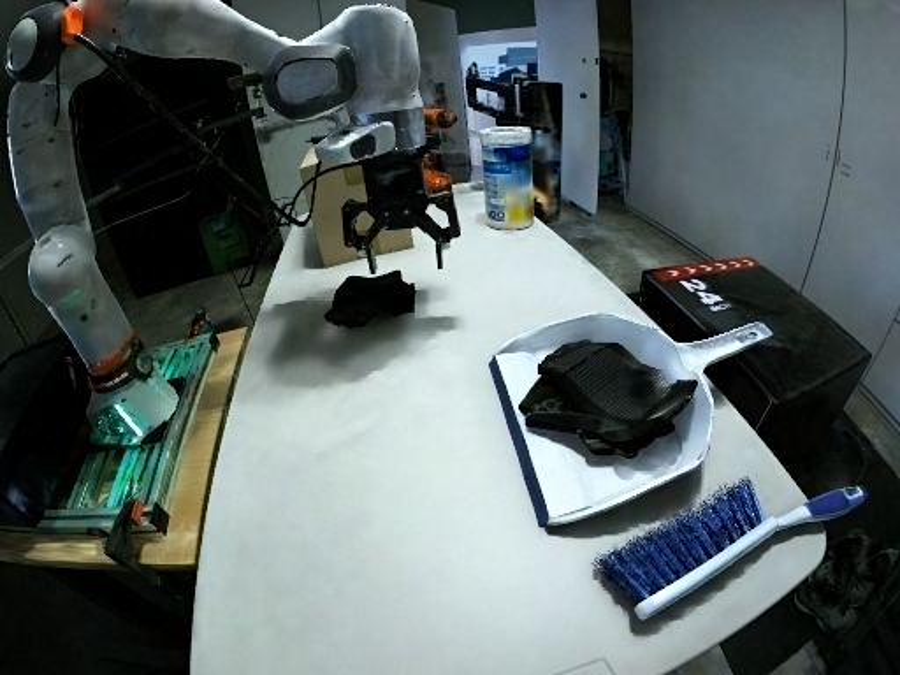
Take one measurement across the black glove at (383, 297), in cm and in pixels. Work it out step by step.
True size ~ 13.3 cm
Edge pixels: (332, 304), (414, 294)
Size in the image = sqrt((414 - 332)**2 + (304 - 294)**2) = 83 px
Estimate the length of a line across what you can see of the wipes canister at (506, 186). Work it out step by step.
True size ~ 10.2 cm
Edge pixels: (483, 187), (532, 186)
Size in the image = sqrt((532 - 483)**2 + (187 - 186)**2) = 49 px
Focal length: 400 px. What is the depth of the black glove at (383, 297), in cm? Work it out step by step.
Depth = focal length * true size / size in the image = 400 * 13.3 / 83 = 64.1 cm
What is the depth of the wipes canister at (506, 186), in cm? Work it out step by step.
Depth = focal length * true size / size in the image = 400 * 10.2 / 49 = 83.3 cm
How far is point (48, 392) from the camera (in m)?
0.479
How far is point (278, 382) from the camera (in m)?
0.501
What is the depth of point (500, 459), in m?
0.376
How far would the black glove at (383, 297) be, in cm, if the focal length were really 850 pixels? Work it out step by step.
Depth = focal length * true size / size in the image = 850 * 13.3 / 83 = 136.2 cm
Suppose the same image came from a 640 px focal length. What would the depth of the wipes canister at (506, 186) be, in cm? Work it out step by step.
Depth = focal length * true size / size in the image = 640 * 10.2 / 49 = 133.2 cm
